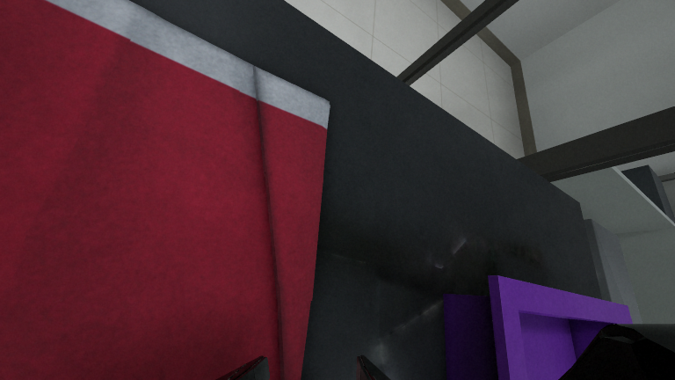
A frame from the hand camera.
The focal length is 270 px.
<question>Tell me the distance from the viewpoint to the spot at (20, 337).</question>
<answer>0.107 m</answer>
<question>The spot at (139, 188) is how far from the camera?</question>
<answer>0.141 m</answer>
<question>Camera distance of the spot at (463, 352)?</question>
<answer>0.216 m</answer>
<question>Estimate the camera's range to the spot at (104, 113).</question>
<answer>0.141 m</answer>
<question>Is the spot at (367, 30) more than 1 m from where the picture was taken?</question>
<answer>yes</answer>
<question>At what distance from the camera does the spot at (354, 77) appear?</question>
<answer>0.263 m</answer>
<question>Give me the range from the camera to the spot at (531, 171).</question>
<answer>0.431 m</answer>
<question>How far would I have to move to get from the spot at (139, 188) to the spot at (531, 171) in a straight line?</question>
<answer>0.510 m</answer>
